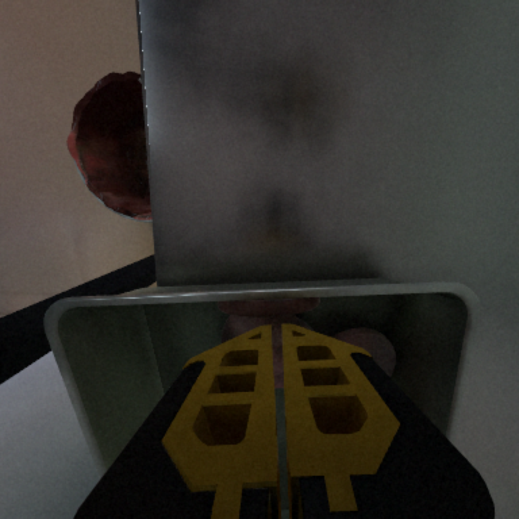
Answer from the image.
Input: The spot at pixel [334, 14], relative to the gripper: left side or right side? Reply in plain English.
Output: The side of the gripper that the spot at pixel [334, 14] is on is the right.
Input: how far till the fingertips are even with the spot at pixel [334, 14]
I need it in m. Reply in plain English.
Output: The forward offset of the spot at pixel [334, 14] from the gripper's fingertips along the gripper's pointing direction is 0.097 m.
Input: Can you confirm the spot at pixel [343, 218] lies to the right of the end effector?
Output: Yes.
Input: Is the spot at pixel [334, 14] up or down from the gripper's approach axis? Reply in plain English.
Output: In the end effector's frame, the vertical direction toward the spot at pixel [334, 14] is up.
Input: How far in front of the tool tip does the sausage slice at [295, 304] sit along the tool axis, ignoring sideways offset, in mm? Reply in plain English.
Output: Along the gripper's pointing direction, the sausage slice at [295, 304] lies ahead of the fingertips by 9 mm.
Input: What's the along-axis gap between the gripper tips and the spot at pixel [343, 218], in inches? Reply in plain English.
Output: Depth-wise, along the approach, the spot at pixel [343, 218] lies in front of the fingers by 2.8 in.
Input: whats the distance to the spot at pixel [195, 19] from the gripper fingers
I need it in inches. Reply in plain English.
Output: Right now, the spot at pixel [195, 19] is 6.7 in from the gripper tips.
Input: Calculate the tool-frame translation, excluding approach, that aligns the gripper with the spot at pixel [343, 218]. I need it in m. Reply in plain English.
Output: To line the gripper up with the spot at pixel [343, 218] in its own frame, it should move 0.048 m right and 0.030 m up.
